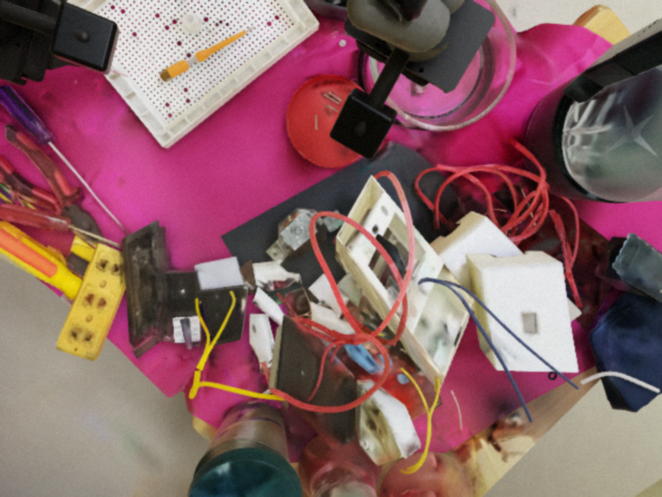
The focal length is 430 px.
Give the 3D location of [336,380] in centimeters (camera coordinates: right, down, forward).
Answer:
(0.7, 15.2, 49.9)

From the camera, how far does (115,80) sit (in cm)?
50.4

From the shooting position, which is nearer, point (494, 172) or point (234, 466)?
point (234, 466)

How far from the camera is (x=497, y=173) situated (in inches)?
20.38

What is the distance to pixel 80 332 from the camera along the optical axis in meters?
0.50

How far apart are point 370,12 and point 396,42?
0.131ft

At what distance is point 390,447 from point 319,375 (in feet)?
0.42

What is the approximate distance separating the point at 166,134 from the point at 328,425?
1.286ft

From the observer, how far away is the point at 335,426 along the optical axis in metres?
0.50

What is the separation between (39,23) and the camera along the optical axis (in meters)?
0.34

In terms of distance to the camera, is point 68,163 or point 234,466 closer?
point 234,466

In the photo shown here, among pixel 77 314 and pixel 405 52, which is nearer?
pixel 405 52

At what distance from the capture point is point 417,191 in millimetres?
535

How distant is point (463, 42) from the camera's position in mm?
340

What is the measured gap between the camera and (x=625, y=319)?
0.55m

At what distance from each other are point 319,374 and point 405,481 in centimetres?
20.5

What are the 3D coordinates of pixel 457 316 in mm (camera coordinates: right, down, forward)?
(159, 85, 546)
